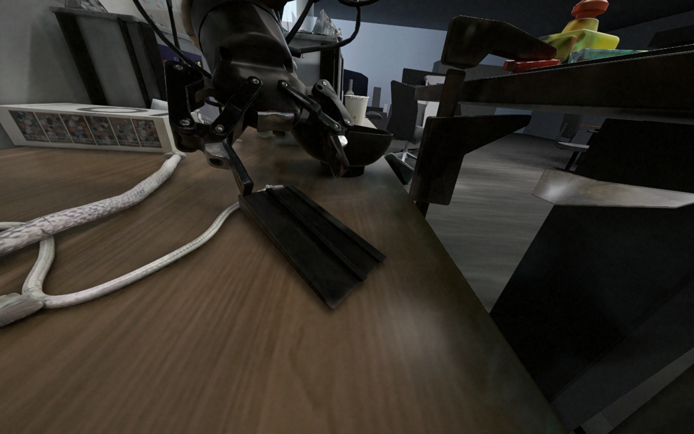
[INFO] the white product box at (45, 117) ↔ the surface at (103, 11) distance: 238 mm
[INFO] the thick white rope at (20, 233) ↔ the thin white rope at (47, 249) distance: 18 mm
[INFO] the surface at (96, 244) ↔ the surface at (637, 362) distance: 425 mm
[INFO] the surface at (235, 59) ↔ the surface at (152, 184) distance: 163 mm
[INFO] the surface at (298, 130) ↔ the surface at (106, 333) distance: 199 mm
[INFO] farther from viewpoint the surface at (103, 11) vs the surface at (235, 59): The surface at (103, 11)
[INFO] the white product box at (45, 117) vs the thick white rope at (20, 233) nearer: The thick white rope
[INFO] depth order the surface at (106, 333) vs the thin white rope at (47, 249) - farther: The thin white rope at (47, 249)
